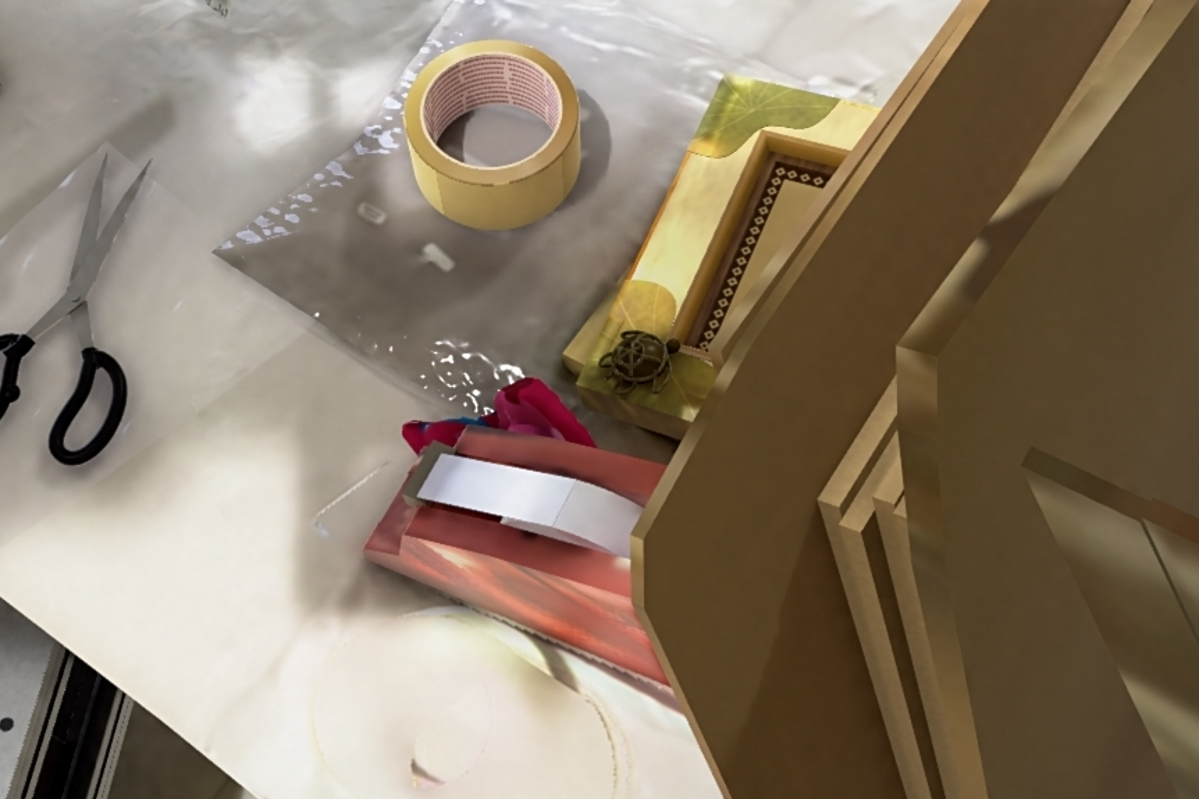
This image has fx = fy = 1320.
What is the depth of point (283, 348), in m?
0.74
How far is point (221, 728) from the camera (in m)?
0.65
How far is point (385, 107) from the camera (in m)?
0.81
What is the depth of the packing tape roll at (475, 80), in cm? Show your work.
Physical size ≈ 10.8 cm
Opposite edges: (491, 40), (491, 229)
Size in the image = 229 - 40 = 189 px
Distance from the camera = focal length · physical size / size in the image = 1320 · 10.8 / 189 = 75.4 cm
